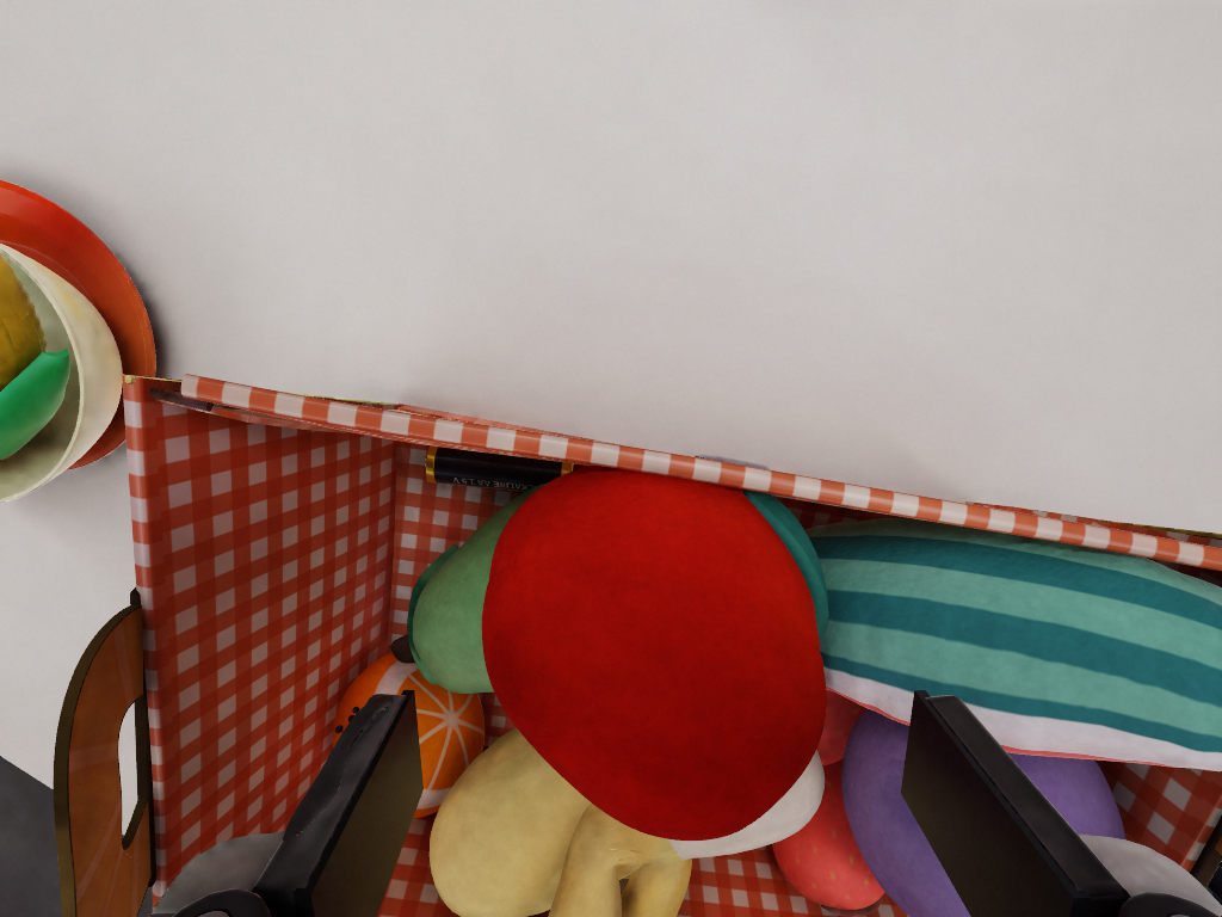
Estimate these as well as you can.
> From this photo, how wide is the red plush toy at 629,571 (inches)?
2.6 inches
> Work out how far the red plush toy at 629,571 is from the camera's viewpoint. (in inches)
4.3 inches
